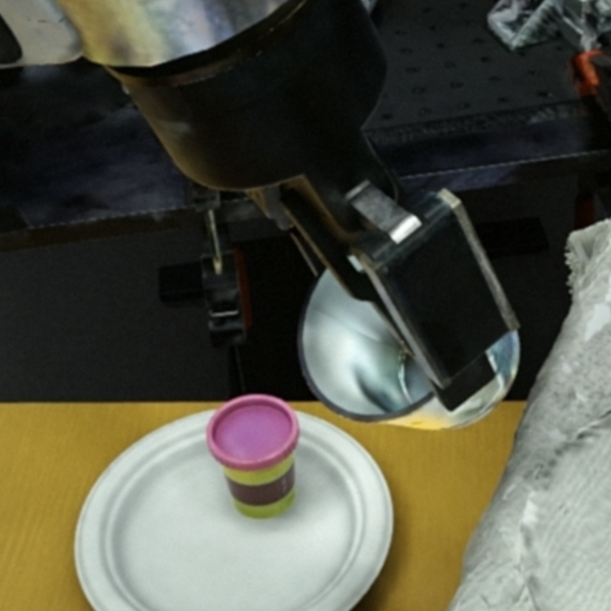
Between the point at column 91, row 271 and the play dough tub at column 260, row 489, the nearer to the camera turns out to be the play dough tub at column 260, row 489.
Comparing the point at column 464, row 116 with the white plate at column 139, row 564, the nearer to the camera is the white plate at column 139, row 564.
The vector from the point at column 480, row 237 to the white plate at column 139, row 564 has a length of 137 cm.
